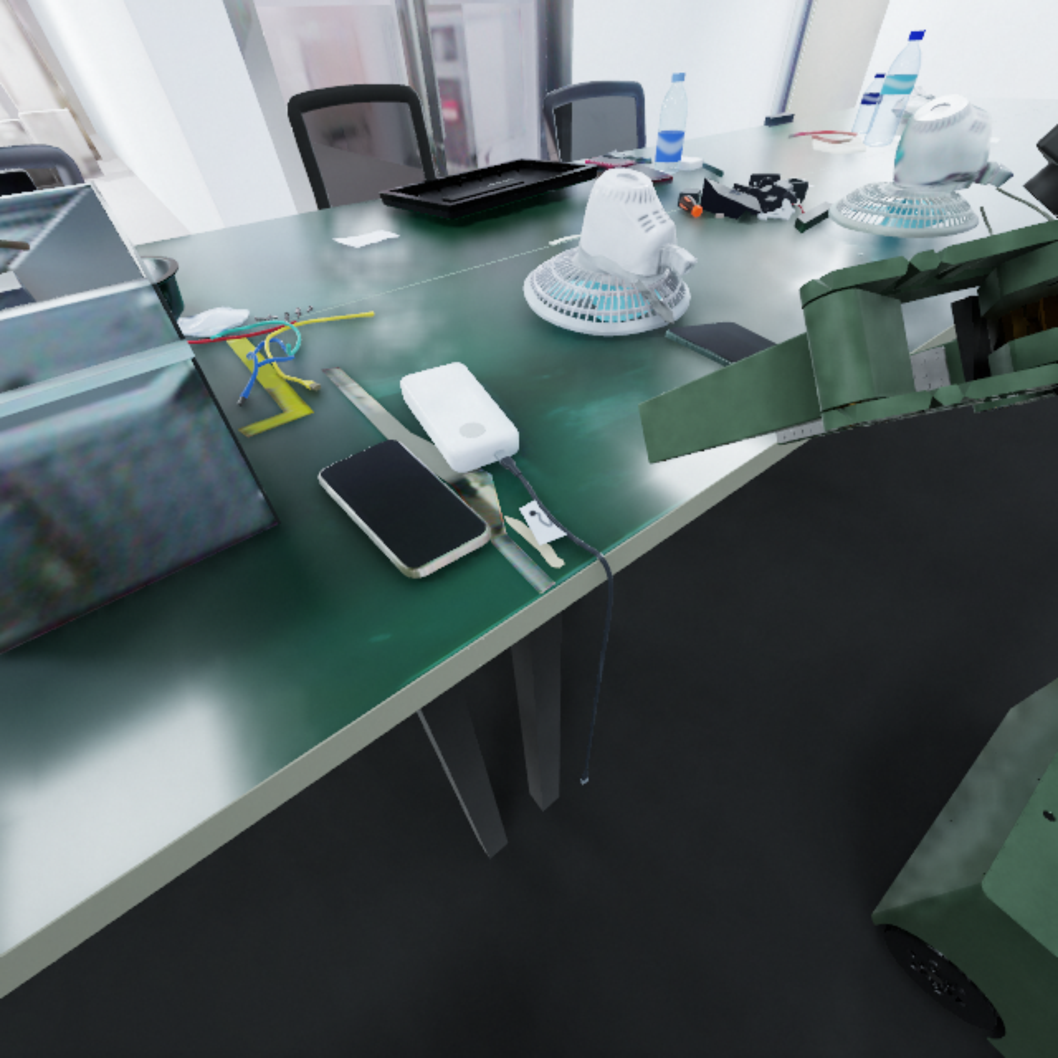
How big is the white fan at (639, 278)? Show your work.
True span ~ 15.9 cm
Endpoints: (580, 236), (684, 311)
Apparent span = sqrt((684 - 580)**2 + (311 - 236)**2) = 128 px
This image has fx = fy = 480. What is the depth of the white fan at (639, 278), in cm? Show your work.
Depth = focal length * true span / apparent span = 480 * 15.9 / 128 = 59.6 cm
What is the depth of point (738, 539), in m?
1.352
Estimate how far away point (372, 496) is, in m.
0.381
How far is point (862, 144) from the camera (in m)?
1.486
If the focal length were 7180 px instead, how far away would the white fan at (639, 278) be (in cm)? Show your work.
Depth = focal length * true span / apparent span = 7180 * 15.9 / 128 = 891.9 cm
